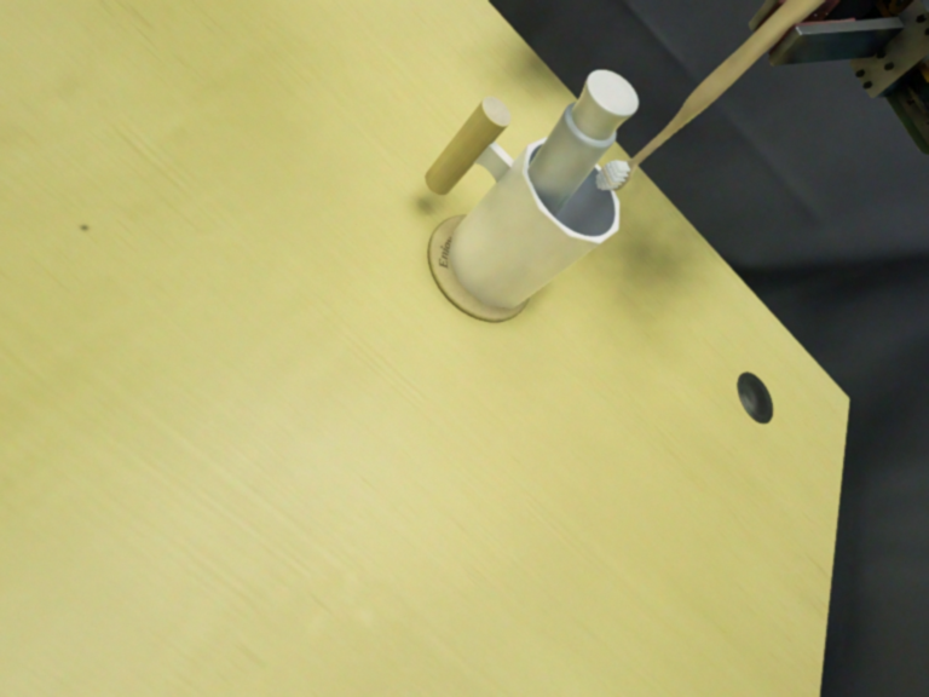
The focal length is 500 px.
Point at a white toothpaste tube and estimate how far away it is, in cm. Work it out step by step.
Location: (569, 166)
Endpoints: (543, 142), (587, 176)
Size in pixels = √((587 - 543)² + (176 - 142)²) = 56 px
True size ≈ 3.4 cm
Distance = focal length · true size / size in pixels = 500 · 3.4 / 56 = 30.4 cm
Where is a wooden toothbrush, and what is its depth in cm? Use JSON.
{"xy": [624, 170], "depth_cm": 32.3}
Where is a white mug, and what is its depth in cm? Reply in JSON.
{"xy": [520, 242], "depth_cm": 34.2}
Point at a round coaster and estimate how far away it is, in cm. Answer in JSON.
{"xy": [437, 240], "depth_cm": 40.5}
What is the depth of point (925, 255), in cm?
86.6
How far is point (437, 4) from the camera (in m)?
0.526
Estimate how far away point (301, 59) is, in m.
0.410
